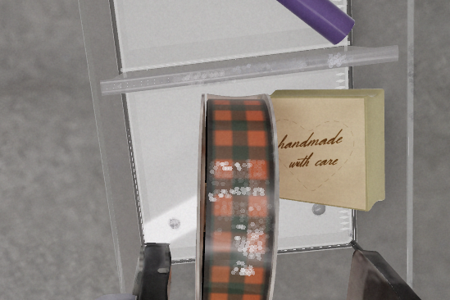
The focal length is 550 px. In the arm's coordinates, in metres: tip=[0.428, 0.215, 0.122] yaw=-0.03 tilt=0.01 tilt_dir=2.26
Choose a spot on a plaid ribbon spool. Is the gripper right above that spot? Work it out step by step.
Plaid ribbon spool: pixel (229, 125)
Going straight down, the gripper lands at: (245, 242)
Gap right in the picture ~ -0.006 m
Gap up in the picture ~ 0.037 m
Picture right, in the arm's axes = (cos(yaw), sin(yaw)) = (cos(-0.03), sin(-0.03)) = (1.000, -0.030)
Picture up, in the arm's axes = (-sin(yaw), cos(yaw)) = (0.030, 1.000)
Move = gap right * picture right + gap up * picture up = -0.006 * (1.000, -0.030) + 0.037 * (0.030, 1.000) = (-0.005, 0.037) m
New position = tip + move = (0.428, 0.215) + (-0.005, 0.037) = (0.423, 0.252) m
Distance to move = sqrt((-0.005)**2 + 0.037**2) = 0.037 m
Lined up (within 0.02 m)? 0.037 >= 0.02, so no
